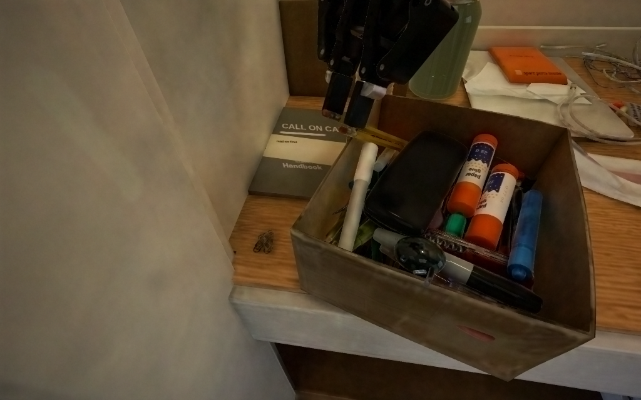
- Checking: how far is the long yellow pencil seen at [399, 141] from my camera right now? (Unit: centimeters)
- 34.0 cm
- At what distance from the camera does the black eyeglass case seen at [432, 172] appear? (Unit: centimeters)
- 29.1 cm
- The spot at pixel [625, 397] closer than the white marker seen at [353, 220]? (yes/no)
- no
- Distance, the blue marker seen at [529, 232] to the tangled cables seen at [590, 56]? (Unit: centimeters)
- 60.4 cm
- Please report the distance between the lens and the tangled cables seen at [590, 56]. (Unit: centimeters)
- 59.7 cm
